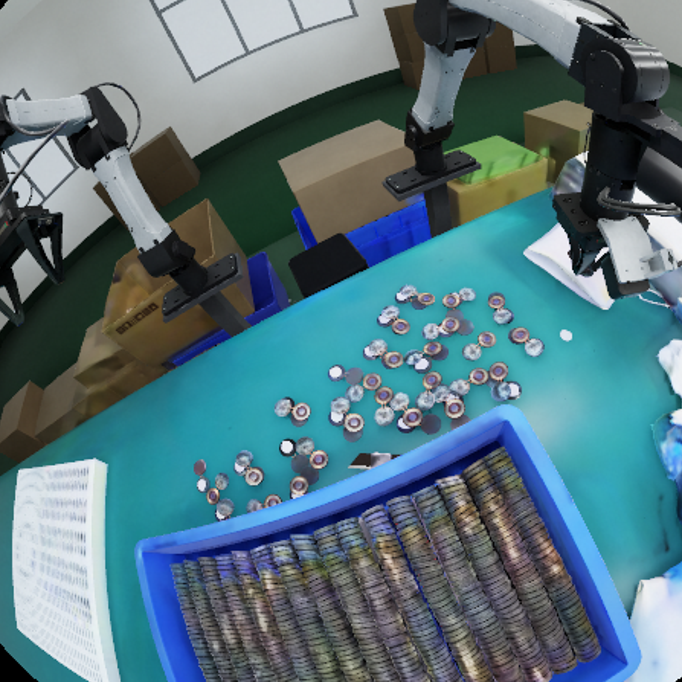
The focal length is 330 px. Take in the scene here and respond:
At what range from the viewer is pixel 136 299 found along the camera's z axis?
4.780 feet

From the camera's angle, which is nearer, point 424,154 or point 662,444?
point 662,444

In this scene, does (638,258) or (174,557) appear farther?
(174,557)

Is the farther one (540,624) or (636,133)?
(540,624)

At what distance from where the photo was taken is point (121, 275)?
1.375 meters

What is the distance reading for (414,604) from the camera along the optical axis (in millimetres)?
222

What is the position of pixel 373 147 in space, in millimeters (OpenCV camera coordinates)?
(122, -774, 1155)

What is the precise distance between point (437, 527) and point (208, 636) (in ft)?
0.955

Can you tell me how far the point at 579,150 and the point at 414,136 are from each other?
1.618 meters

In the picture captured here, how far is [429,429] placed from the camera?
0.360 m

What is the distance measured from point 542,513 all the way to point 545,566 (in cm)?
5.9

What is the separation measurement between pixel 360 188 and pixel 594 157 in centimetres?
108.3

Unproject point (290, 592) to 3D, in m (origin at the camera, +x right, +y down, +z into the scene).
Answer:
(-0.053, 0.253, 0.261)

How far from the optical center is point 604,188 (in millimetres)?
206

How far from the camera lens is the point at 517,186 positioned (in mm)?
1478

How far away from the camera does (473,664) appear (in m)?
0.172

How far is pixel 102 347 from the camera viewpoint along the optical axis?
147.4cm

